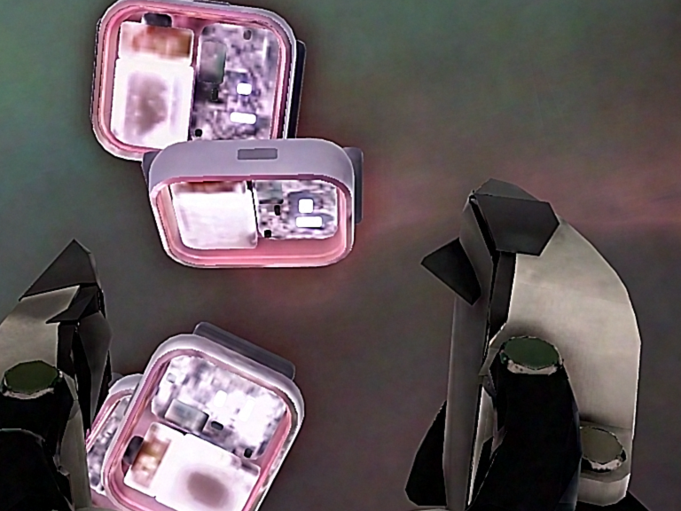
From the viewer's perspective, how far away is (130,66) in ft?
0.703

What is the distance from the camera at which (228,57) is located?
215 mm

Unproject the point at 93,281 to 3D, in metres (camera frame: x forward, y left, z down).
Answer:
(0.154, 0.041, 0.004)

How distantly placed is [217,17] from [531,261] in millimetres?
110

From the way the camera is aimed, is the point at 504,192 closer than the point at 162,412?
Yes

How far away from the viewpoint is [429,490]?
17.1cm

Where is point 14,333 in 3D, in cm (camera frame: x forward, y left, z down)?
(14.2, 4.9, 1.2)

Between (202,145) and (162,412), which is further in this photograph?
(162,412)

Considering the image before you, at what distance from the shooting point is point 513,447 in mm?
106

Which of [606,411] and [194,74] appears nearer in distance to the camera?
[606,411]

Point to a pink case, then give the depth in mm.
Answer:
(254,203), 218 mm

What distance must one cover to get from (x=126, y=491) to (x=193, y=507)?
0.016 m

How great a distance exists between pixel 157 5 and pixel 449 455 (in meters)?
0.116

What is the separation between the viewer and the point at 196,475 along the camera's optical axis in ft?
0.742

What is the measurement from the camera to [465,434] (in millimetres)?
153

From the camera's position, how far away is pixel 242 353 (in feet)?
0.732

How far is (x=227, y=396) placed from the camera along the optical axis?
0.732 feet

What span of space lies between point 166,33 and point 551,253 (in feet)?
0.387
